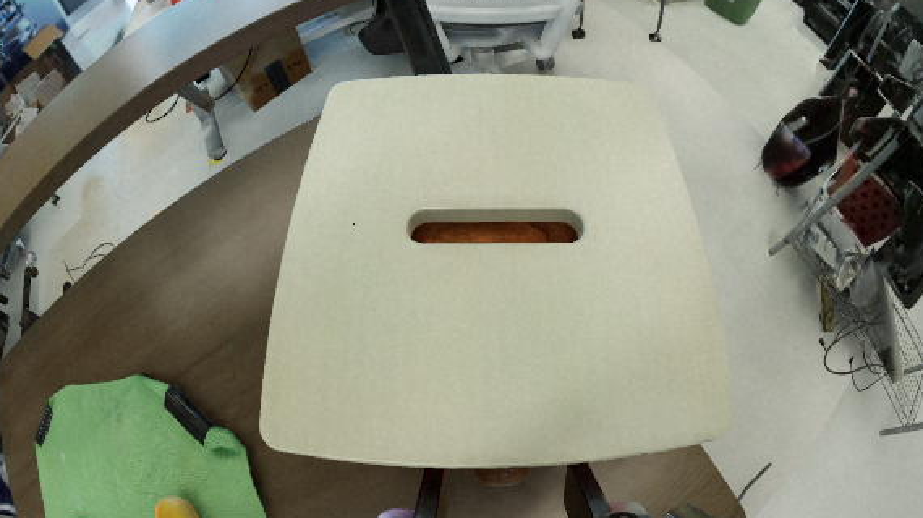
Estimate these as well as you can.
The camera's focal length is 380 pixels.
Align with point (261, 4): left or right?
Left, judging by the image.
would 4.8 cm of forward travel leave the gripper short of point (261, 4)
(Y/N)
N
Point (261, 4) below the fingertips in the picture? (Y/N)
N.
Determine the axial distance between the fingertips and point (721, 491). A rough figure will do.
Roughly 4 cm.
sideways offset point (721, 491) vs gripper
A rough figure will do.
Something like 14 cm right.
